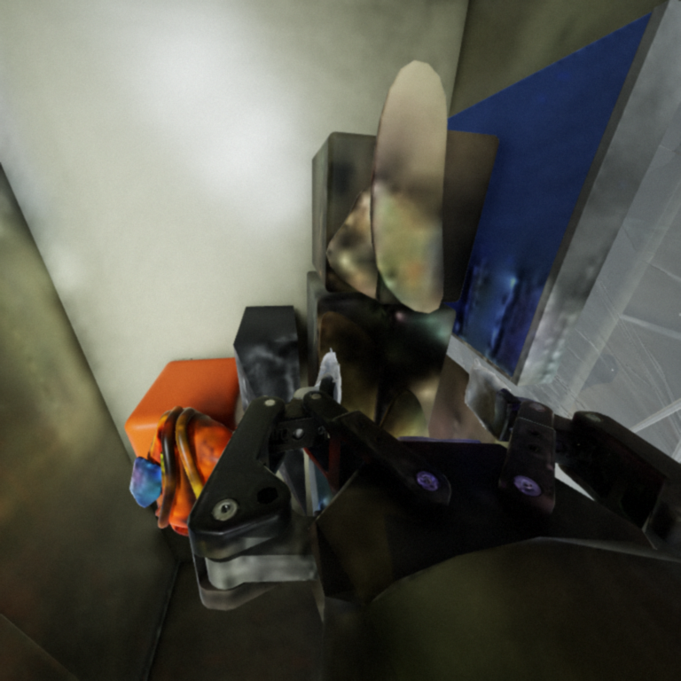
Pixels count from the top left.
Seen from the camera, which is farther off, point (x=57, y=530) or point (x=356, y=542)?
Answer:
point (x=57, y=530)
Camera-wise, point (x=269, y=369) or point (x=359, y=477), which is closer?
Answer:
point (x=359, y=477)
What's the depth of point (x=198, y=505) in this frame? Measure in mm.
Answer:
64 millimetres
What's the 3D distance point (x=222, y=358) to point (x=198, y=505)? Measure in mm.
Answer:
217 millimetres
